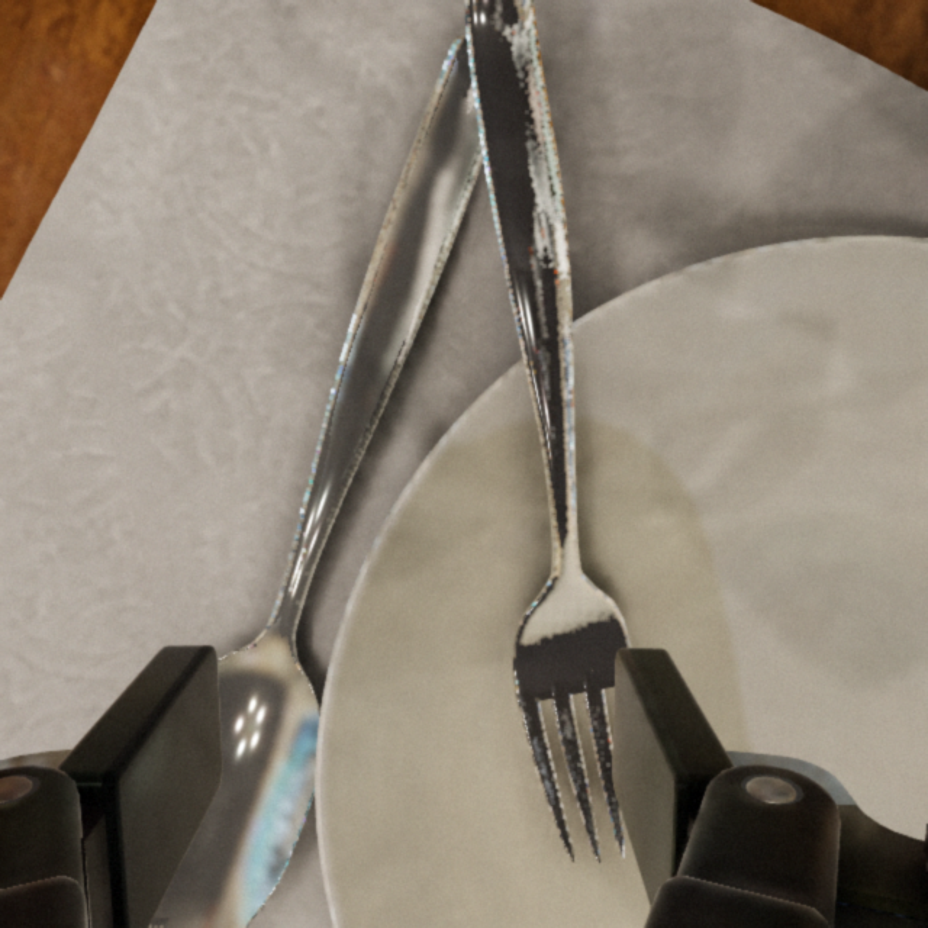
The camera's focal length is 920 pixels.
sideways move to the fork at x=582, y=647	3 cm right
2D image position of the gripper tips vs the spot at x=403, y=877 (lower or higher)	higher
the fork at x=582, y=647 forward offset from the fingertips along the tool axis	6 cm
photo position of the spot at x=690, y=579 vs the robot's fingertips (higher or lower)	higher
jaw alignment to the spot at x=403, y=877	1 cm left; 6 cm down
